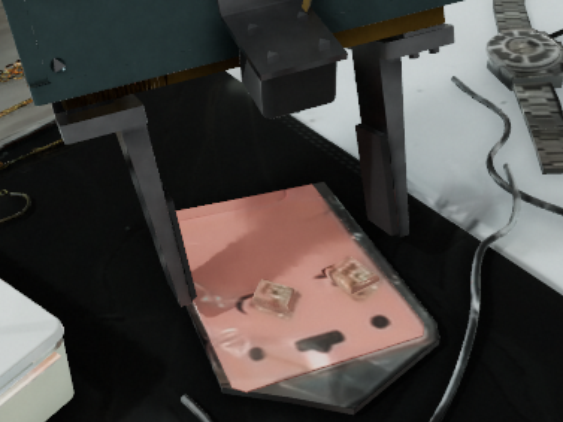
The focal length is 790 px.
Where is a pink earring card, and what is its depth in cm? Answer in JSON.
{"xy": [320, 321], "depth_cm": 29.3}
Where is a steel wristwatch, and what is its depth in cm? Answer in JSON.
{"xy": [520, 67], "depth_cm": 40.5}
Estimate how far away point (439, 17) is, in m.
0.273
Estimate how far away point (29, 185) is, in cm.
37.1
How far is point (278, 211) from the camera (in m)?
0.339
